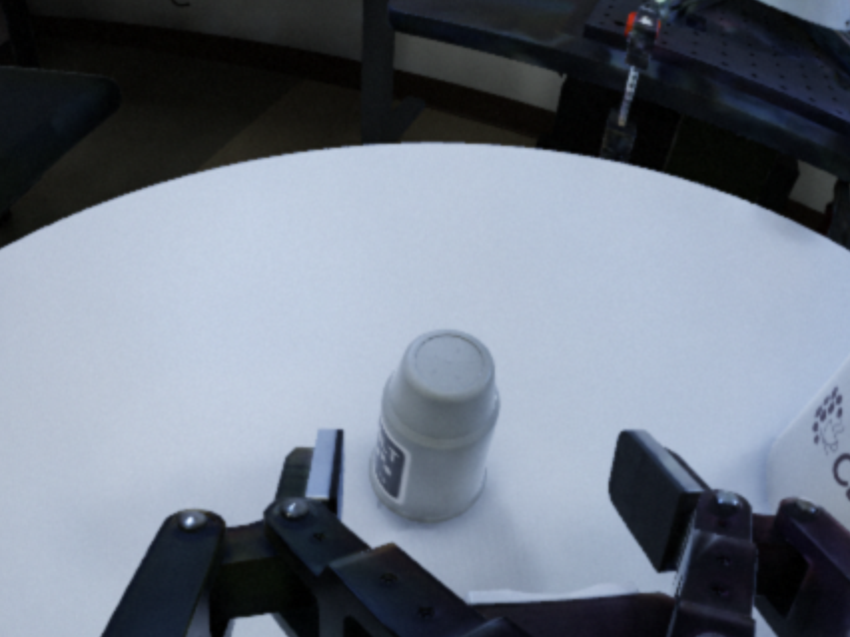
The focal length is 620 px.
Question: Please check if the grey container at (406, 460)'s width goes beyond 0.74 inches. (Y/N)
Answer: Y.

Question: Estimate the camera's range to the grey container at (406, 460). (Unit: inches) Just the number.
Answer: 7.8

